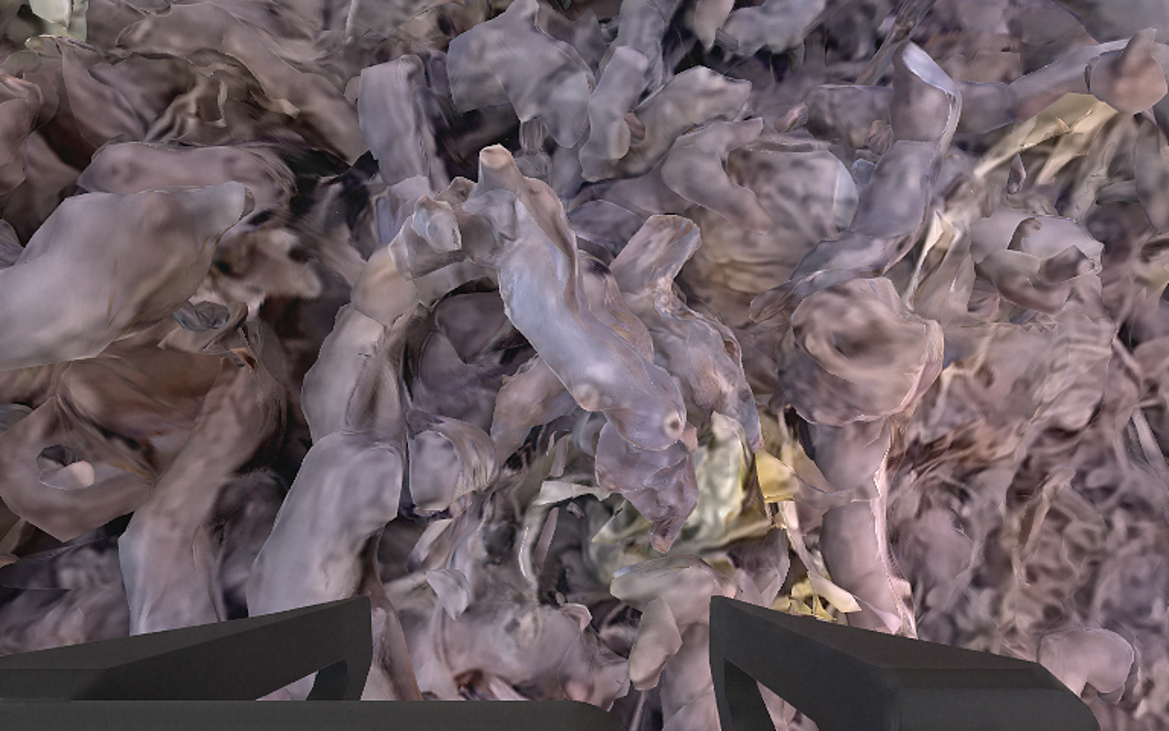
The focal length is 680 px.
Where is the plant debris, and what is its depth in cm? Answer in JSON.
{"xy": [308, 101], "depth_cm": 41.4}
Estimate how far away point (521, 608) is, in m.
0.332
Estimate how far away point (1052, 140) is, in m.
0.480
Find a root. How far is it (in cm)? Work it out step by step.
Position in the image: (81, 264)
Edge pixels: (113, 193), (135, 334)
Span in the image = √((135 - 113)² + (334 - 193)²) = 143 px
Physical span ≈ 4.6 cm
Depth = focal length · physical span / span in the image = 680 · 4.6 / 143 = 21.9 cm
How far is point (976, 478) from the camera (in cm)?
51.5
